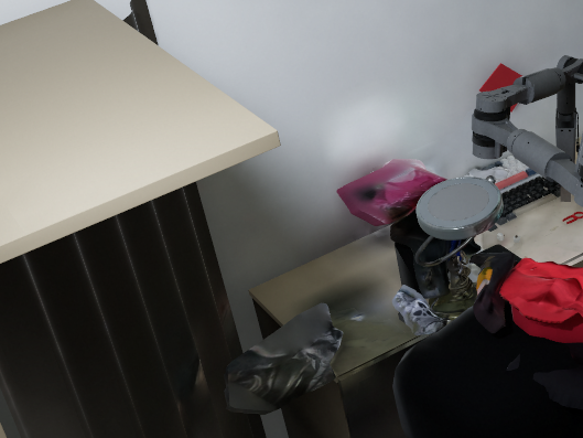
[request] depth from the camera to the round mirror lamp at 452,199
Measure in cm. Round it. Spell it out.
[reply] Two hundred thirty-nine centimetres.
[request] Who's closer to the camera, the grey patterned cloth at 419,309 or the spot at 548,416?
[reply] The spot at 548,416.
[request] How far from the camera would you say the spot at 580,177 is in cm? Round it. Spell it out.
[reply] Two hundred three centimetres.
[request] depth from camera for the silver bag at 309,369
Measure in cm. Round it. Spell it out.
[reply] Two hundred thirty-nine centimetres.
